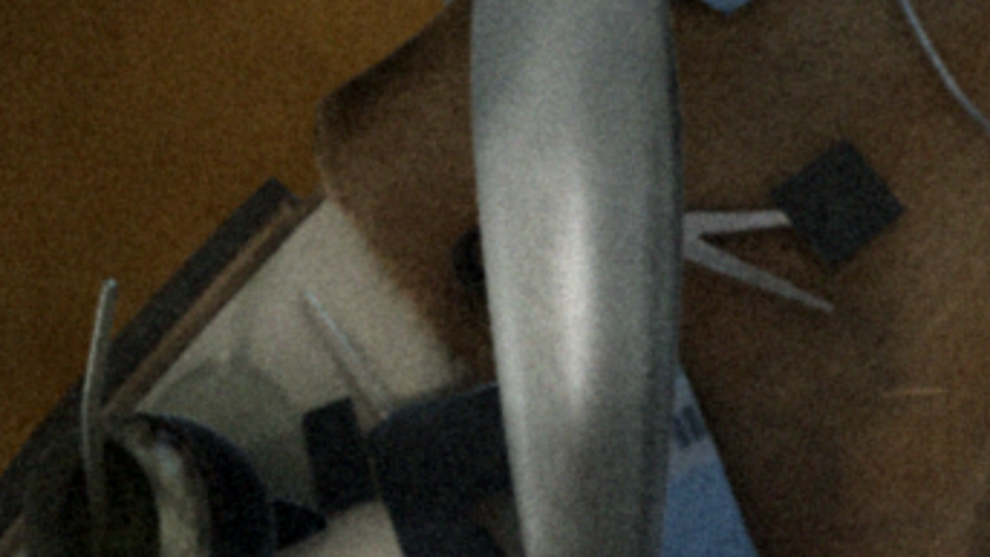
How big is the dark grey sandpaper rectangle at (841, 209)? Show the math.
Real size ≈ 4.4 cm
Edge pixels: (808, 164), (865, 241)
Apparent size = √((865 − 808)² + (241 − 164)²) = 96 px
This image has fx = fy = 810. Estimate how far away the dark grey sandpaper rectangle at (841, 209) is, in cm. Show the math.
Depth = focal length × real size / apparent size = 810 × 4.4 / 96 = 37.1 cm
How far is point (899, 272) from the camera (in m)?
0.337
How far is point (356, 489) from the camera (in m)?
0.348
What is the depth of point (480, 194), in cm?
8.5
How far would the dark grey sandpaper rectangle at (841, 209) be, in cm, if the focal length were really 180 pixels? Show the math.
Depth = focal length × real size / apparent size = 180 × 4.4 / 96 = 8.3 cm
